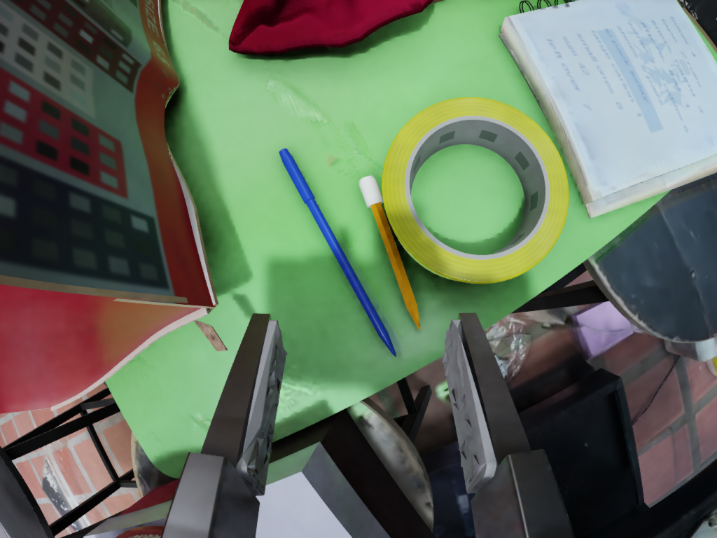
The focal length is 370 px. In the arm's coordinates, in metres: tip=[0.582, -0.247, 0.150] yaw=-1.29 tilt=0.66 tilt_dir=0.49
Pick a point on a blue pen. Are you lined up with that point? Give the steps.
Blue pen: pixel (336, 249)
Spot straight below the gripper: (396, 298)
Error right in the image ≈ -0.040 m
Error up in the image ≈ 0.031 m
Image right, in the arm's axes = (cos(yaw), sin(yaw)) = (cos(-1.29), sin(-1.29)) = (0.277, -0.961)
Image up, in the arm's axes = (-sin(yaw), cos(yaw)) = (0.961, 0.277)
Move = error right * image right + error up * image up = -0.040 * (0.277, -0.961) + 0.031 * (0.961, 0.277) = (0.019, 0.047) m
Goal = tip + move = (0.582, -0.247) + (0.019, 0.047) = (0.601, -0.200) m
Distance to move = sqrt(0.019^2 + 0.047^2) = 0.051 m
Lined up (within 0.02 m)? 0.051 >= 0.02, so no
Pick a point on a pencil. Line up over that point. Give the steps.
Pencil: pixel (371, 187)
Spot straight below the gripper: (396, 298)
Error right in the image ≈ -0.016 m
Error up in the image ≈ 0.071 m
Image right, in the arm's axes = (cos(yaw), sin(yaw)) = (cos(-1.29), sin(-1.29)) = (0.277, -0.961)
Image up, in the arm's axes = (-sin(yaw), cos(yaw)) = (0.961, 0.277)
Move = error right * image right + error up * image up = -0.016 * (0.277, -0.961) + 0.071 * (0.961, 0.277) = (0.064, 0.035) m
Goal = tip + move = (0.582, -0.247) + (0.064, 0.035) = (0.646, -0.212) m
Distance to move = sqrt(0.064^2 + 0.035^2) = 0.073 m
Lined up before moving (within 0.02 m)? 0.073 >= 0.02, so no
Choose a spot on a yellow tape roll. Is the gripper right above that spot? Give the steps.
Yellow tape roll: pixel (531, 169)
Spot straight below the gripper: (396, 298)
Error right in the image ≈ 0.085 m
Error up in the image ≈ 0.078 m
Image right, in the arm's axes = (cos(yaw), sin(yaw)) = (cos(-1.29), sin(-1.29)) = (0.277, -0.961)
Image up, in the arm's axes = (-sin(yaw), cos(yaw)) = (0.961, 0.277)
Move = error right * image right + error up * image up = 0.085 * (0.277, -0.961) + 0.078 * (0.961, 0.277) = (0.099, -0.060) m
Goal = tip + move = (0.582, -0.247) + (0.099, -0.060) = (0.681, -0.307) m
Distance to move = sqrt(0.099^2 + (-0.060)^2) = 0.116 m
Lined up (within 0.02 m)? 0.116 >= 0.02, so no
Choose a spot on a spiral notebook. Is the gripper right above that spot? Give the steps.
Spiral notebook: pixel (638, 127)
Spot straight below the gripper: (396, 298)
Error right in the image ≈ 0.179 m
Error up in the image ≈ 0.120 m
Image right, in the arm's axes = (cos(yaw), sin(yaw)) = (cos(-1.29), sin(-1.29)) = (0.277, -0.961)
Image up, in the arm's axes = (-sin(yaw), cos(yaw)) = (0.961, 0.277)
Move = error right * image right + error up * image up = 0.179 * (0.277, -0.961) + 0.120 * (0.961, 0.277) = (0.165, -0.139) m
Goal = tip + move = (0.582, -0.247) + (0.165, -0.139) = (0.747, -0.386) m
Distance to move = sqrt(0.165^2 + (-0.139)^2) = 0.216 m
Lined up (within 0.02 m)? 0.216 >= 0.02, so no
